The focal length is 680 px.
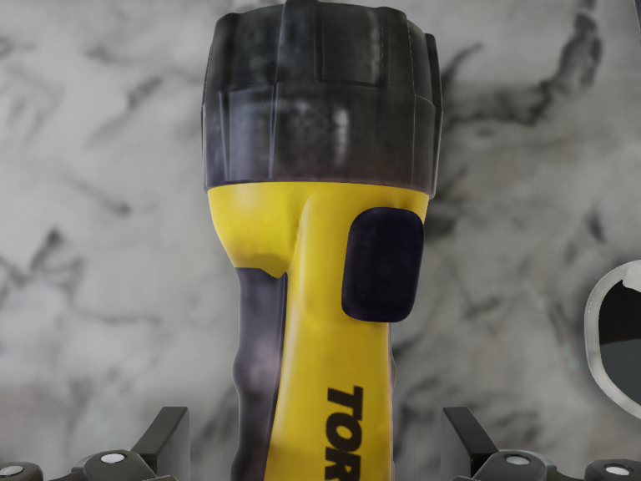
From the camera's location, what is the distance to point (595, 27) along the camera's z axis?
223 millimetres

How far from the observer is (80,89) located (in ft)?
0.761

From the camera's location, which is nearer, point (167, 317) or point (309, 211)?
point (309, 211)

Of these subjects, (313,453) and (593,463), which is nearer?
(593,463)

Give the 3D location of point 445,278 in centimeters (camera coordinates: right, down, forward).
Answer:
(4.0, 1.2, 21.8)

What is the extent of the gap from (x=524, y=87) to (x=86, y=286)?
0.518 feet

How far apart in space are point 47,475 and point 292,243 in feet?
0.407

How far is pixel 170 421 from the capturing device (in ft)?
0.561

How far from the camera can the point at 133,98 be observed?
9.08 inches

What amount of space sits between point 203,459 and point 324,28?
0.138m

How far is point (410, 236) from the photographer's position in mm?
165

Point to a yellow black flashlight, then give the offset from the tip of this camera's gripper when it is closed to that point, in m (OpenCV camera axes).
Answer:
(298, 99), offset (-0.004, -0.087, -0.035)

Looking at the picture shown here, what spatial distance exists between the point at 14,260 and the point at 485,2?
0.179 metres

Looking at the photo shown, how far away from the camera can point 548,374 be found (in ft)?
0.701

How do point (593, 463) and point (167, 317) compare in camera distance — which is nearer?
point (593, 463)

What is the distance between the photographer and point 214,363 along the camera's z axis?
22.1cm

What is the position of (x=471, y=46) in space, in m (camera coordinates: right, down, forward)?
(0.050, -0.064, 0.225)

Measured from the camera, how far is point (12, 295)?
0.227 metres
